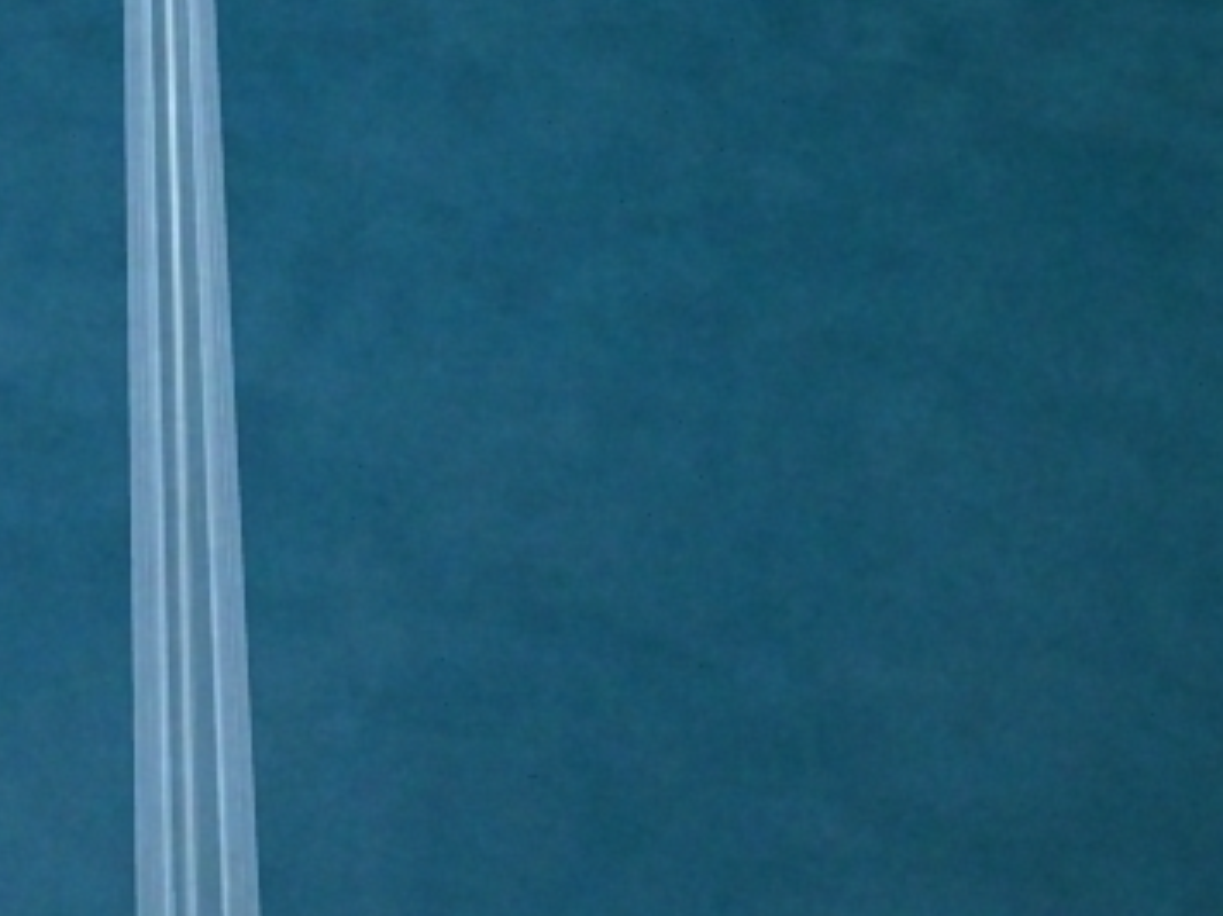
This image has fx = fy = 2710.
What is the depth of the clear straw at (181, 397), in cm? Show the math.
Real size ≈ 1.1 cm
Edges: (127, 399), (233, 396)
Size in pixels = √((233 − 127)² + (399 − 396)²) = 106 px
Distance = focal length × real size / size in pixels = 2710 × 1.1 / 106 = 28.1 cm
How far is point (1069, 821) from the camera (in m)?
0.250
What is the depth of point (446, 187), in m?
0.307
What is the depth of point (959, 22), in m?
0.325
